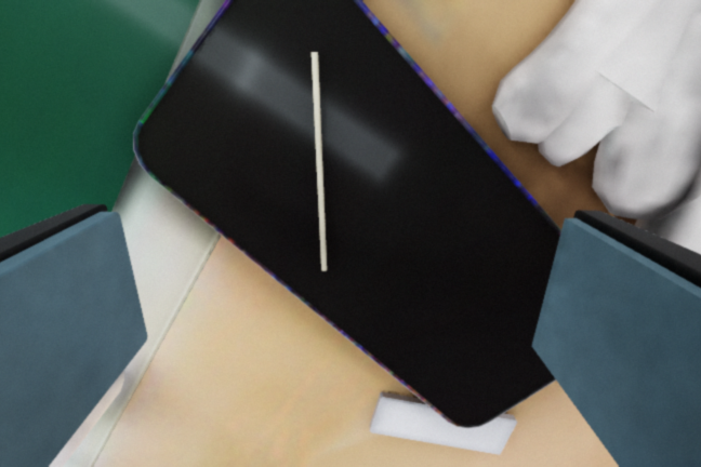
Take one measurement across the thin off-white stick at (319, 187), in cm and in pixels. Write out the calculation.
Real span ≈ 6.1 cm
Opposite edges: (314, 52), (323, 271)
Apparent span = √((323 - 314)² + (271 - 52)²) = 219 px
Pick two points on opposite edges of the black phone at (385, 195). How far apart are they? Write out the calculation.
Real span ≈ 7.4 cm
Opposite edges: (299, 300), (456, 110)
Apparent span = √((456 - 299)² + (300 - 110)²) = 246 px
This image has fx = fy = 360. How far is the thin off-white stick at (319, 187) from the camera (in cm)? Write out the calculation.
Distance from the camera = focal length · real span / apparent span = 360 · 6.1 / 219 = 10.0 cm
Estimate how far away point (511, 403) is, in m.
0.134
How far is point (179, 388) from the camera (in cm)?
15.3
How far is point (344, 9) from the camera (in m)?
0.090
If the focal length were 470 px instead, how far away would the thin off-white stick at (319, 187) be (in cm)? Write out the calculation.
Distance from the camera = focal length · real span / apparent span = 470 · 6.1 / 219 = 13.1 cm
